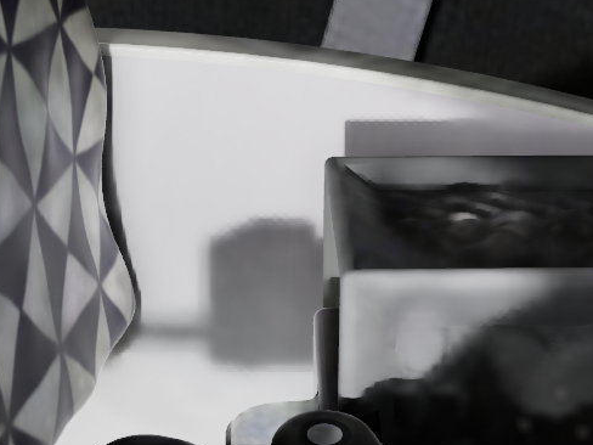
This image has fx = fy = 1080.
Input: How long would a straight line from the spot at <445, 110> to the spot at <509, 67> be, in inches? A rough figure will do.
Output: about 30 in
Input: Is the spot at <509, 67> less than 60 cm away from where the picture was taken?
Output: no
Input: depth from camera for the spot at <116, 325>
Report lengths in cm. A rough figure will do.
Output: about 21 cm
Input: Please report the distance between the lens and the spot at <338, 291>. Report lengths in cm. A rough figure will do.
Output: about 18 cm
